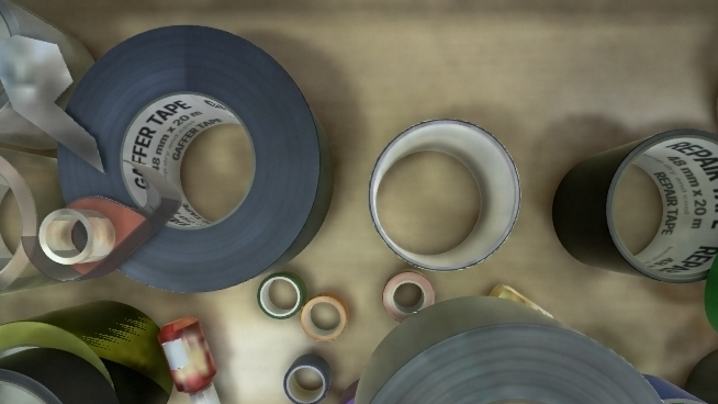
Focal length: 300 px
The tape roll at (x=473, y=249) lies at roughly 7.3 inches from the camera.
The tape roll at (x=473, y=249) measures 3.3 inches across.
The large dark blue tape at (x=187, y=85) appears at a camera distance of 6.7 inches.
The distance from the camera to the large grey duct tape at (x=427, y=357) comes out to 4.6 inches.
